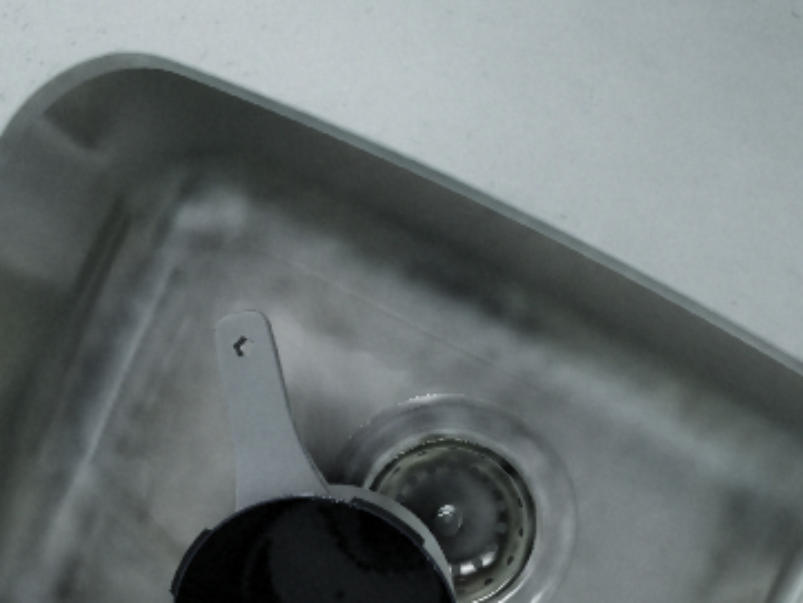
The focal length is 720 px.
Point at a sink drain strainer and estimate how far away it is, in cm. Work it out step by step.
Location: (439, 501)
Edges: (417, 445), (516, 578)
Apparent span = √((516 − 417)² + (578 − 445)²) = 166 px
Physical span ≈ 8.0 cm
Distance from the camera = focal length × physical span / apparent span = 720 × 8.0 / 166 = 34.7 cm
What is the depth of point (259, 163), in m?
0.310
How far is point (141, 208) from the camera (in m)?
0.311
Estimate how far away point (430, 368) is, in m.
0.332
